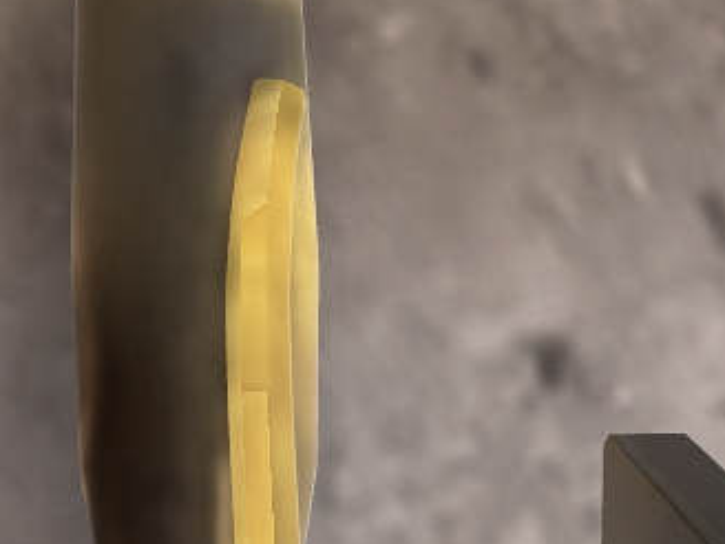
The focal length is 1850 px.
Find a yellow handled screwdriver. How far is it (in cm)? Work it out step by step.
Pixel: (237, 253)
Edge pixels: (72, 343), (318, 343)
Size in pixels = 318 - 72 = 246 px
Actual size ~ 2.9 cm
Distance = focal length * actual size / size in pixels = 1850 * 2.9 / 246 = 21.8 cm
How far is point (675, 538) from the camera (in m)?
0.13
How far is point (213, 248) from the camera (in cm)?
21.5
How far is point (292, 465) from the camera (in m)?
0.21
